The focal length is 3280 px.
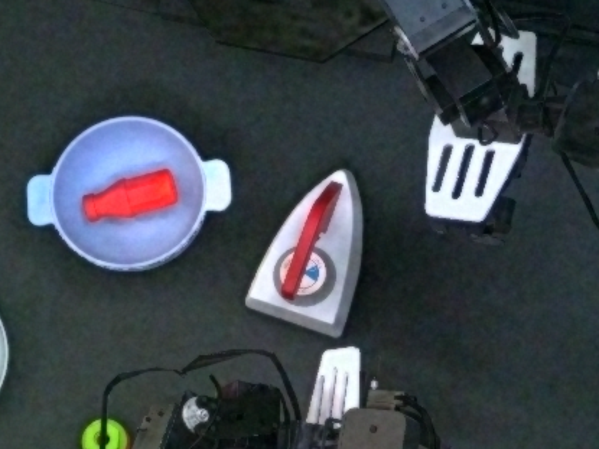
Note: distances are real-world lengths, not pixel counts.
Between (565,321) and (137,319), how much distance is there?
32.5cm

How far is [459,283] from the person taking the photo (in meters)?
2.483

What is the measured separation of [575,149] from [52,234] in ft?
1.735

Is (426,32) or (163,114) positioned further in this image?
(163,114)

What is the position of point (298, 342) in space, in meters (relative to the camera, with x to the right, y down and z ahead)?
(-0.001, 0.090, 2.484)

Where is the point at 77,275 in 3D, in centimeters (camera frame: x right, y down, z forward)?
(-17.0, 3.9, 251.3)

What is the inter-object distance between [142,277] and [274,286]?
109mm

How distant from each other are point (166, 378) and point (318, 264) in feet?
0.481

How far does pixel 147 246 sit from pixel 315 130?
157 mm

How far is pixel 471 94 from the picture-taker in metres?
2.126

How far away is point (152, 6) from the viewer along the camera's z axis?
2.558 meters

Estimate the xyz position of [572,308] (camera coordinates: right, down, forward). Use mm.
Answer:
(206, 63, 2470)

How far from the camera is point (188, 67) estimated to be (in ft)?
8.342

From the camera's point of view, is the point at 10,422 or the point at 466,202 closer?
the point at 466,202

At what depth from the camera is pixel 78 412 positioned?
2488 mm

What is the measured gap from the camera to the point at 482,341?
8.107ft

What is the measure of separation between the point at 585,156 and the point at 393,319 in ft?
1.205

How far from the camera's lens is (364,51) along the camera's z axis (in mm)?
2501

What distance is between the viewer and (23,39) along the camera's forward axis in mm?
2561

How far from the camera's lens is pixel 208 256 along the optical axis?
2.507 m
